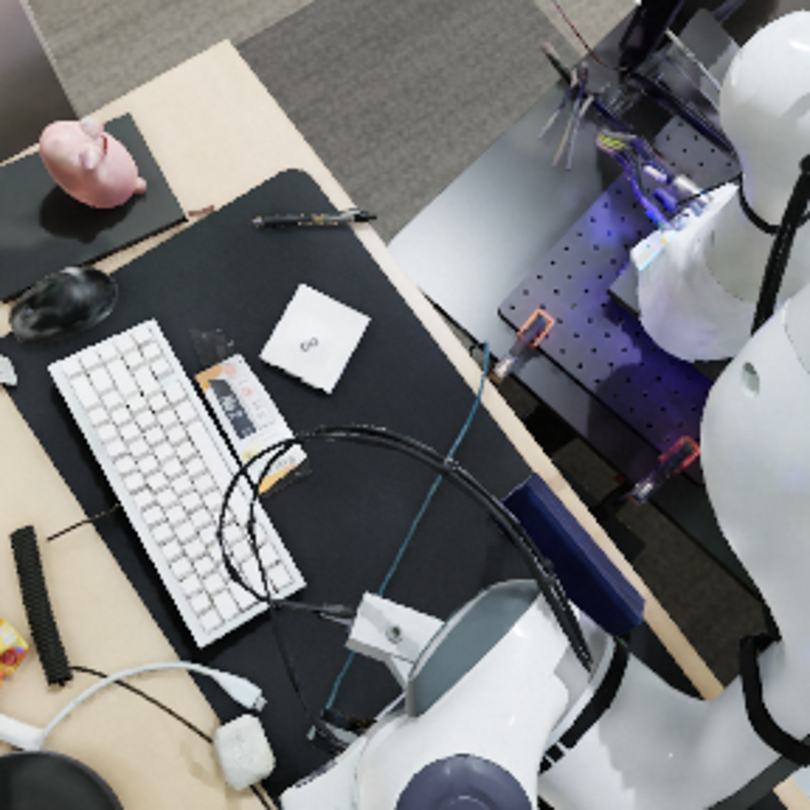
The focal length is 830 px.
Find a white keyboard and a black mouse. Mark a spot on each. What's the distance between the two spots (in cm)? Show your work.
White keyboard: pixel (161, 496), depth ≈ 81.0 cm
Black mouse: pixel (54, 310), depth ≈ 85.4 cm
Offset in the image plane ≈ 22.3 cm
Depth offset = 85.4 − 81.0 = 4.4 cm
Distance = √(offset in the image plane² + depth offset²) = √(22.3² + 4.4²) = 22.7 cm
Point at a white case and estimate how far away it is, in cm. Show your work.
Position in the image: (248, 763)
Edge pixels: (230, 720), (254, 781)
Span in the image = √((254 − 230)² + (781 − 720)²) = 66 px
Actual span ≈ 5.9 cm
Depth = focal length × actual span ÷ span in the image = 830 × 5.9 ÷ 66 = 74.2 cm
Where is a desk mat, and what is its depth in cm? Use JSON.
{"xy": [400, 372], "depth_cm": 90.1}
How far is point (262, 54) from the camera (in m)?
1.838
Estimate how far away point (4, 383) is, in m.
0.863
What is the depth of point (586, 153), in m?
1.021
